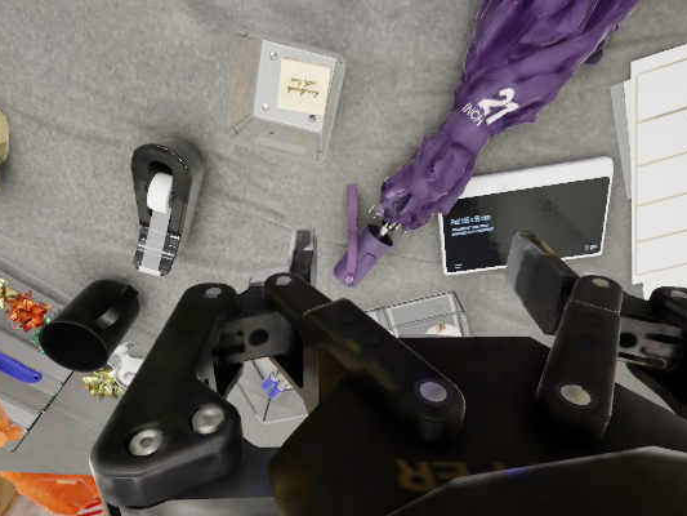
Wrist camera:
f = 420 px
| farther of the purple umbrella at (499, 75) and the black tape dispenser at (168, 235) | The black tape dispenser |
| farther of the point at (257, 299) and the clear box at (250, 81) | The clear box at (250, 81) |
| farther of the point at (313, 511) and the point at (513, 50) | The point at (513, 50) |
| farther of the point at (467, 66) and the point at (99, 377) | The point at (99, 377) |
| farther of the point at (536, 427) and the point at (195, 13) | The point at (195, 13) |
